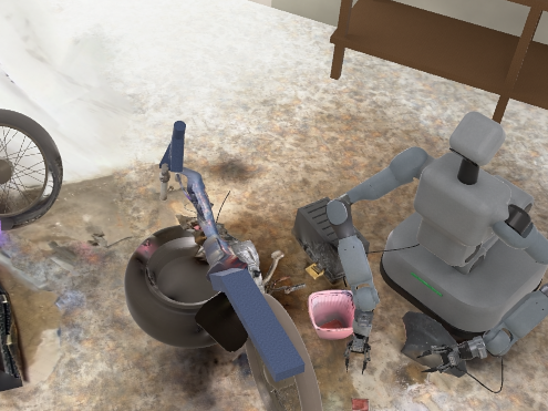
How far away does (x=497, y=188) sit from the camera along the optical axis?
2753 millimetres

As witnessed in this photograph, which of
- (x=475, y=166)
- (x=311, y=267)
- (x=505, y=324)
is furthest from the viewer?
(x=311, y=267)

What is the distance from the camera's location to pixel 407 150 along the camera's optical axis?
289.3 centimetres

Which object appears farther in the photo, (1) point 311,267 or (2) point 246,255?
(1) point 311,267

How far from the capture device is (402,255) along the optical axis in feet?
10.615

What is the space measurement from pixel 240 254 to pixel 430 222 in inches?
29.17

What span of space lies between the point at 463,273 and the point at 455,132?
774 millimetres

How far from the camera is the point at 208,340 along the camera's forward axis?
3.081m

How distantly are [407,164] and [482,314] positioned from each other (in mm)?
710

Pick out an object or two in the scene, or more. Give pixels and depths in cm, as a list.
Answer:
- motorcycle assembly (215,256): 288.1 cm

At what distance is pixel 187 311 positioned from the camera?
3.066 m

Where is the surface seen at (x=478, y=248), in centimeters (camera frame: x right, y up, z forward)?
(81.2, -17.1, 305.4)

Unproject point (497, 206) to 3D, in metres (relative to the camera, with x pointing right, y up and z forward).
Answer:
(0.789, -0.004, 2.718)

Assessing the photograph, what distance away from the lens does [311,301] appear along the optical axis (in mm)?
3216

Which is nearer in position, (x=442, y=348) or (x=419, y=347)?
(x=442, y=348)

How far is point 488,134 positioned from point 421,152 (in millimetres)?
361

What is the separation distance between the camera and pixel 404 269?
10.611ft

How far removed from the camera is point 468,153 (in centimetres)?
257.3
